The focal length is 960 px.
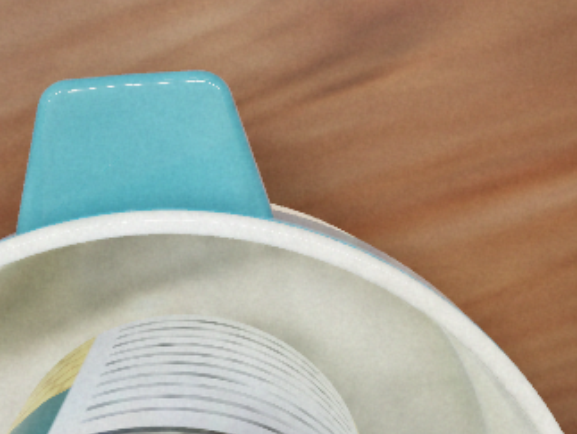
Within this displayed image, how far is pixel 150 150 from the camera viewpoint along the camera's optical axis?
0.426 ft

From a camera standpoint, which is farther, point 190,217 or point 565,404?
point 565,404

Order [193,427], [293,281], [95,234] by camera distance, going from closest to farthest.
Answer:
[193,427] < [95,234] < [293,281]

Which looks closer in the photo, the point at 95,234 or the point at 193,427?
the point at 193,427

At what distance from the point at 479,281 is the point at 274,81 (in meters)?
0.057

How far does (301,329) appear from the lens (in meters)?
0.189

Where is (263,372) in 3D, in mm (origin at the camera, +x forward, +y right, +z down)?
(137, -4, 22)

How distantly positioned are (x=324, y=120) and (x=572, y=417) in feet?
0.258

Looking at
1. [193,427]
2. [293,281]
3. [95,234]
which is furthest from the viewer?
[293,281]

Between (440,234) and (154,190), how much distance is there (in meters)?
0.078

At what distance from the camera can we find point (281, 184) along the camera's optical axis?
0.189 metres

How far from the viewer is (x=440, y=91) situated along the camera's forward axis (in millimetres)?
188

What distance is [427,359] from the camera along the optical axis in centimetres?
19.0

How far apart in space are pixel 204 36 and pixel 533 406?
9.5 centimetres

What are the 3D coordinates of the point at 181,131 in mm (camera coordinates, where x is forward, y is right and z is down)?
(130, -15, -12)

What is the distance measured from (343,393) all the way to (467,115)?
60 mm

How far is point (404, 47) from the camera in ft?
0.612

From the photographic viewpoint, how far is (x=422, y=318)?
0.617 ft

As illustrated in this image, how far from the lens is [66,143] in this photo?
0.424 feet

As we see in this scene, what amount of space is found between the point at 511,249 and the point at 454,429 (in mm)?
38

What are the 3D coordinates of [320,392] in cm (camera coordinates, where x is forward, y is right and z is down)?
(14.8, 0.5, 2.7)

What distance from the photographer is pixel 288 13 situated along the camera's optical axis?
7.28 inches

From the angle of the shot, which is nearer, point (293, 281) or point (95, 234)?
point (95, 234)
